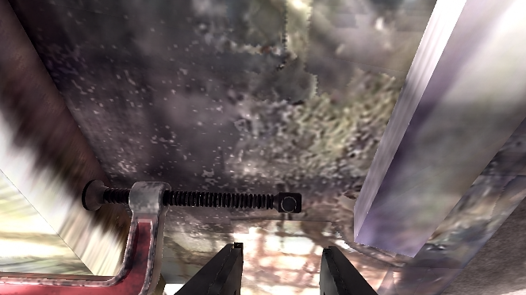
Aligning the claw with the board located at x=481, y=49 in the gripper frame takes 2.6 inches right and 2.5 inches up.
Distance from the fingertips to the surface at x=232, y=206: 3.0 inches.
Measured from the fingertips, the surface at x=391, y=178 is 2.8 inches away.
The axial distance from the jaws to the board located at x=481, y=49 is 1.2 inches.
